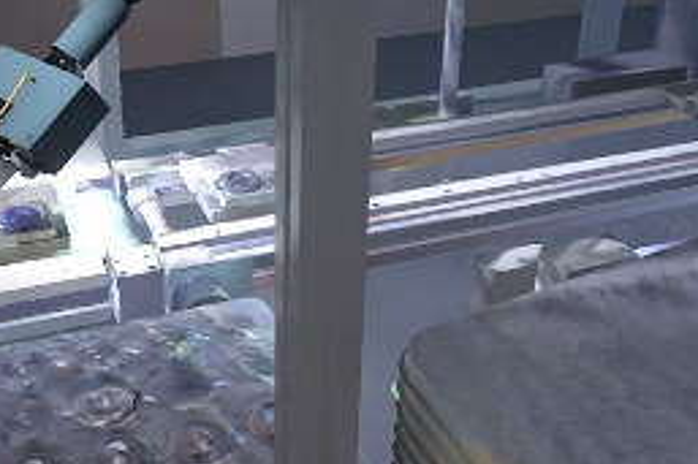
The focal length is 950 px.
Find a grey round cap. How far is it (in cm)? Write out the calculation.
Position in the image: (109, 411)
Opposite edges: (73, 405), (132, 405)
Size in pixels = 132 - 73 = 59 px
True size ≈ 4.5 cm
Depth = focal length * true size / size in pixels = 950 * 4.5 / 59 = 72.5 cm
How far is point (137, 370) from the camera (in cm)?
75.2
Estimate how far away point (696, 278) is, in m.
0.587
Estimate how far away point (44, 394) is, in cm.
72.6
